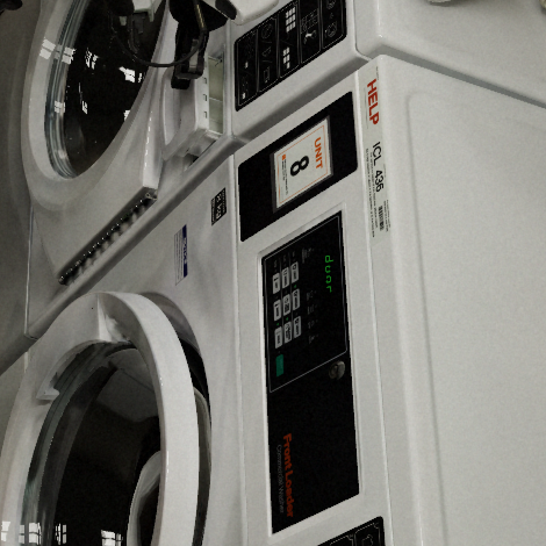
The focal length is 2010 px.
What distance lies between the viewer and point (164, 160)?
97.53 inches

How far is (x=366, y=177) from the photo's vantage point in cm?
218.8

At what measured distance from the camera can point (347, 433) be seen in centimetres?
207.8

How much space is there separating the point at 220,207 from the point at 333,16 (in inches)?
10.43

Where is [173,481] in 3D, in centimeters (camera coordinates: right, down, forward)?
(-11.1, 23.3, 224.3)

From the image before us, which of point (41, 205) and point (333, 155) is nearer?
point (333, 155)

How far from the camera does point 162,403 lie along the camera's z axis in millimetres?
2284

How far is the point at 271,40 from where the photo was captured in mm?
2412

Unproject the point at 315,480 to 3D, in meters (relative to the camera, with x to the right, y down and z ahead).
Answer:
(0.044, 0.217, 2.095)

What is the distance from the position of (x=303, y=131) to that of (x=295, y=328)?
246 mm

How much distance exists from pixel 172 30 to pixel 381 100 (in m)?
0.469

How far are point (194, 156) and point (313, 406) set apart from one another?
1.611 ft

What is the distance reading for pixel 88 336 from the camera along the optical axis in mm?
2477

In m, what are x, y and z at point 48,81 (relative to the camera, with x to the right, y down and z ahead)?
(-0.334, -0.284, 2.976)

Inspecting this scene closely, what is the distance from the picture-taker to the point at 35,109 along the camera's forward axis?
9.688 ft

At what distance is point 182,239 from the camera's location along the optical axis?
96.96 inches

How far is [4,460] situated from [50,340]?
0.183 m

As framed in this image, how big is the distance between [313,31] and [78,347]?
49.8 cm

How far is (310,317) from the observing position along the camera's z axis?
2.185 meters

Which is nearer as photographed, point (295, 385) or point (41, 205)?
point (295, 385)
